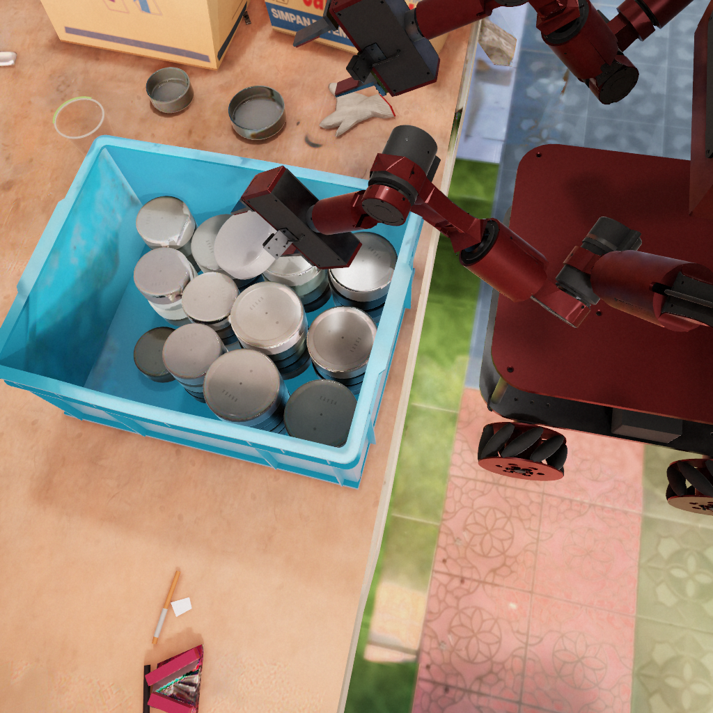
Compare the depth of the round cap at (277, 324) and the point at (99, 381); which is closer to the camera?
round cap at (277, 324)
How much is the distance from the large open grey cap at (253, 120) to the point at (182, 102)? (Unit: cm)
16
What's the depth of the point at (596, 338) in this frame? (Unit: cm)
113
Range to the point at (700, 133)? (Unit: cm)
77
Quick one: the large open grey cap at (253, 120) nearer the lens than the point at (141, 434)? (yes/no)
No
What depth would a depth sensor at the camera report for the point at (640, 180)? (Unit: cm)
124
how far between the round cap at (277, 324) and the point at (208, 168)
(Unit: cm)
28
Please report the distance between the lens and the point at (208, 168). (Unit: cm)
101
